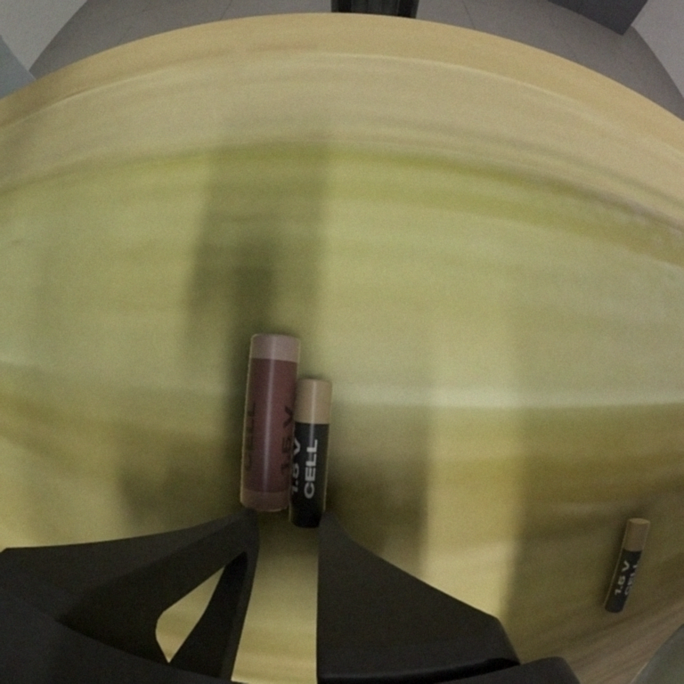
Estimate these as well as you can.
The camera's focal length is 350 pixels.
I'd like the distance from the camera to the dark red battery near column 263, row 492.
Roughly 8.7 centimetres.
What's the camera depth reading for the point at column 306, row 430?
Roughly 9.3 centimetres.
Tell me the distance between the point at column 20, row 462 and the dark red battery near column 263, row 492.
Roughly 11.8 centimetres.
If you measured straight from the point at column 483, row 366 to the point at column 521, row 207 with a ruler, what would you get?
Roughly 6.5 centimetres.
Quick one: depth of the point at column 650, row 366?
Roughly 10.7 centimetres.
Between the point at column 303, row 470 and the point at column 650, row 366, what's the distance?
Roughly 14.6 centimetres.
Less than 5.9 centimetres between the lens and the point at column 303, row 470? (yes/no)
No.
dist the point at column 476, row 286 to the point at column 306, row 430?
Roughly 7.2 centimetres.
